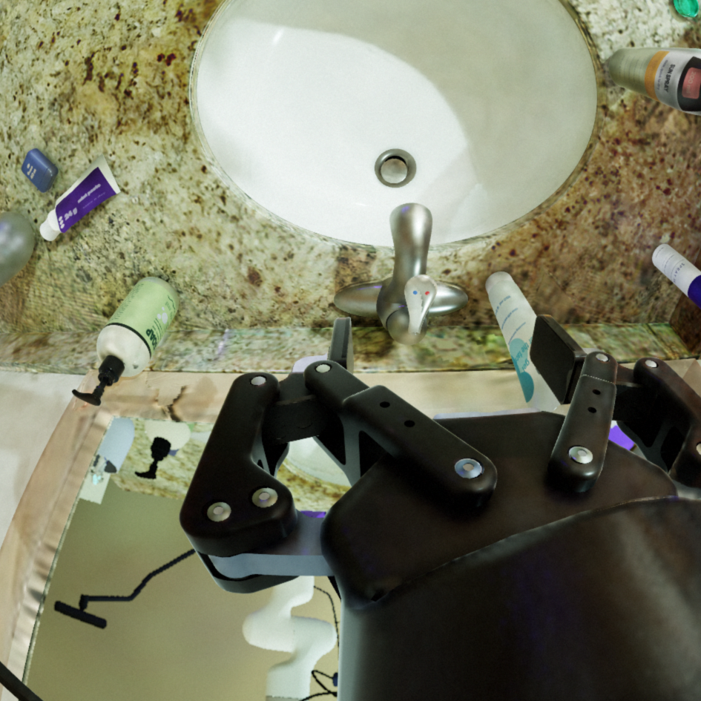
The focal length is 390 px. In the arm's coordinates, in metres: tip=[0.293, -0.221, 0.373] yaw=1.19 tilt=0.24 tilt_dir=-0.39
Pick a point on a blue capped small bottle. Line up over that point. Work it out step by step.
Blue capped small bottle: pixel (682, 279)
Where the gripper would land: (389, 138)
Gap right in the image ≈ 0.347 m
Gap up in the image ≈ -0.085 m
Image right, in the arm's axes = (cos(yaw), sin(yaw)) = (cos(1.19), sin(1.19)) = (0.372, 0.928)
Image up, in the arm's axes = (-sin(yaw), cos(yaw)) = (-0.928, 0.372)
Move = gap right × image right + gap up × image up = 0.347 × (0.372, 0.928) + (-0.085) × (-0.928, 0.372) = (0.208, 0.290) m
Target = tip + move = (0.293, -0.221) + (0.208, 0.290) = (0.501, 0.069) m
Length of the move = √(0.208² + 0.290²) = 0.357 m
Lined up already (within 0.02 m)? 0.357 ≥ 0.02, so no
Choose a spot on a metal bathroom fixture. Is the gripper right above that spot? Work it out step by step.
Metal bathroom fixture: pixel (420, 302)
Where the gripper would land: (389, 138)
Gap right in the image ≈ 0.010 m
Gap up in the image ≈ -0.081 m
Image right, in the arm's axes = (cos(yaw), sin(yaw)) = (cos(1.19), sin(1.19)) = (0.372, 0.928)
Image up, in the arm's axes = (-sin(yaw), cos(yaw)) = (-0.928, 0.372)
Move = gap right × image right + gap up × image up = 0.010 × (0.372, 0.928) + (-0.081) × (-0.928, 0.372) = (0.079, -0.021) m
Target = tip + move = (0.293, -0.221) + (0.079, -0.021) = (0.372, -0.242) m
Length of the move = √(0.079² + (-0.021)²) = 0.082 m
Lined up (within 0.02 m)? 0.082 ≥ 0.02, so no
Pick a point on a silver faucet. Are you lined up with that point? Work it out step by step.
Silver faucet: pixel (415, 226)
Where the gripper would land: (389, 138)
Gap right in the image ≈ 0.009 m
Gap up in the image ≈ -0.034 m
Image right, in the arm's axes = (cos(yaw), sin(yaw)) = (cos(1.19), sin(1.19)) = (0.372, 0.928)
Image up, in the arm's axes = (-sin(yaw), cos(yaw)) = (-0.928, 0.372)
Move = gap right × image right + gap up × image up = 0.009 × (0.372, 0.928) + (-0.034) × (-0.928, 0.372) = (0.035, -0.004) m
Target = tip + move = (0.293, -0.221) + (0.035, -0.004) = (0.328, -0.225) m
Length of the move = √(0.035² + (-0.004)²) = 0.035 m
Lined up (within 0.02 m)? 0.035 ≥ 0.02, so no
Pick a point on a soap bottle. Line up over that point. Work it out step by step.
Soap bottle: pixel (145, 317)
Where the gripper would land: (389, 138)
Gap right in the image ≈ -0.285 m
Gap up in the image ≈ -0.123 m
Image right, in the arm's axes = (cos(yaw), sin(yaw)) = (cos(1.19), sin(1.19)) = (0.372, 0.928)
Image up, in the arm's axes = (-sin(yaw), cos(yaw)) = (-0.928, 0.372)
Move = gap right × image right + gap up × image up = -0.285 × (0.372, 0.928) + (-0.123) × (-0.928, 0.372) = (0.008, -0.310) m
Target = tip + move = (0.293, -0.221) + (0.008, -0.310) = (0.301, -0.531) m
Length of the move = √(0.008² + (-0.310)²) = 0.310 m
Lined up already (within 0.02 m)? 0.310 ≥ 0.02, so no
